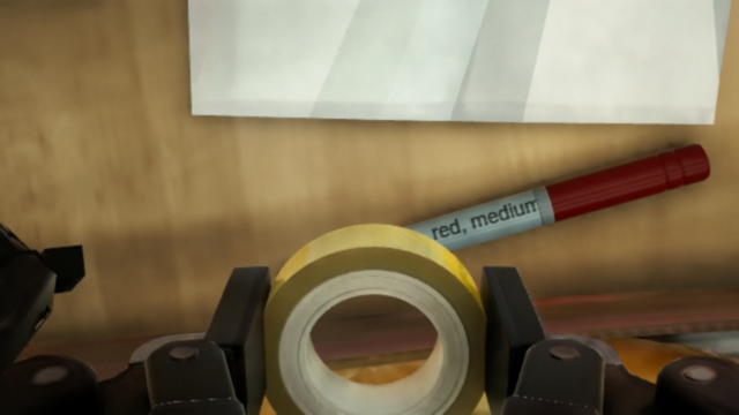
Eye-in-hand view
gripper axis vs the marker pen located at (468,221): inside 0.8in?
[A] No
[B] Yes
A
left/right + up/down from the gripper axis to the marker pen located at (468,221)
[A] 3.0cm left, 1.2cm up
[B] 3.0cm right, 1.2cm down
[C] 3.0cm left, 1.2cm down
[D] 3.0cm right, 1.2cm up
B
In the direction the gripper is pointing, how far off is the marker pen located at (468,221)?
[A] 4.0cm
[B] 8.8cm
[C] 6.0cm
B
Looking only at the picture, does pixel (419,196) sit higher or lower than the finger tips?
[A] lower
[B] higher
B
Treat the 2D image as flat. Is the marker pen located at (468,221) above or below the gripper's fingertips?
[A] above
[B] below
A
